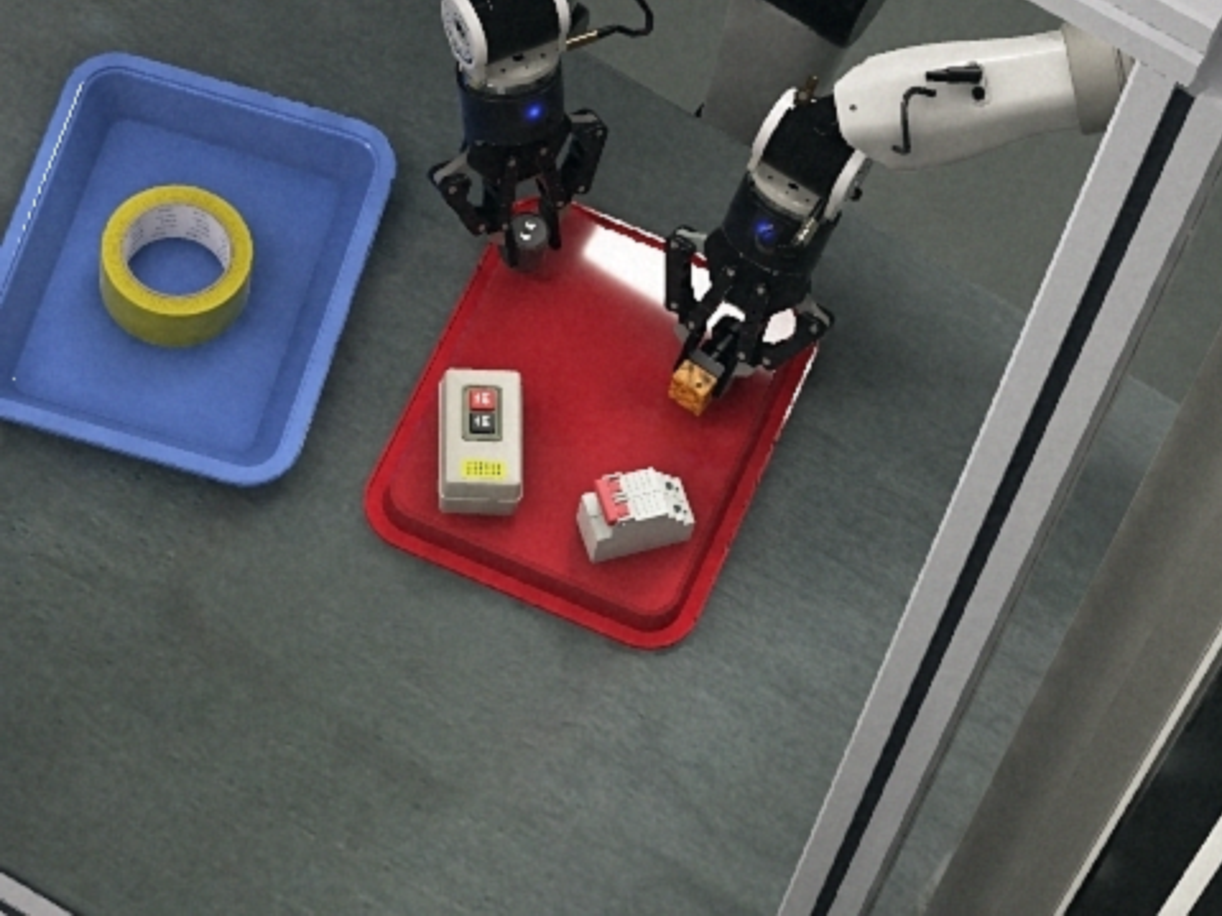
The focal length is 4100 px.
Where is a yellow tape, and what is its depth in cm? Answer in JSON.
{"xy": [139, 215], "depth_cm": 300.9}
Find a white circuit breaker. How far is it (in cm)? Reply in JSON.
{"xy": [605, 534], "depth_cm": 293.4}
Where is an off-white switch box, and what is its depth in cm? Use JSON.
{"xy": [473, 396], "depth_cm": 295.5}
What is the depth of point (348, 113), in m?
3.146
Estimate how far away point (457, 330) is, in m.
3.064
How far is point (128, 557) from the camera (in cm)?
293.8
